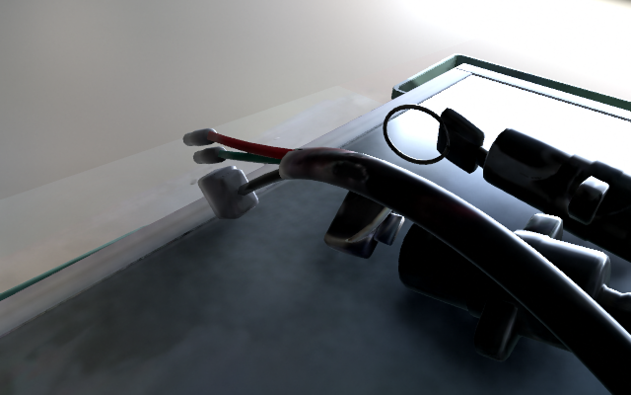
When the key at (456, 135) and the spot at pixel (112, 257) are compared by distance to the camera, the closer is the spot at pixel (112, 257).
The estimated depth of the spot at pixel (570, 201) from the camera is 166 mm.
Of the spot at pixel (280, 253) and the spot at pixel (517, 258), the one with the larger depth is the spot at pixel (280, 253).
The photo places the spot at pixel (506, 279) at a depth of 85 mm.
Relative to the camera, the spot at pixel (206, 353) sits at a depth of 133 mm.
The direct distance between the spot at pixel (280, 253) and the key at (456, 135) works out to 75 mm.
The spot at pixel (318, 269) appears at a camera distance of 162 mm.
The segment joining the spot at pixel (318, 269) and the spot at pixel (517, 258) has a length of 84 mm.
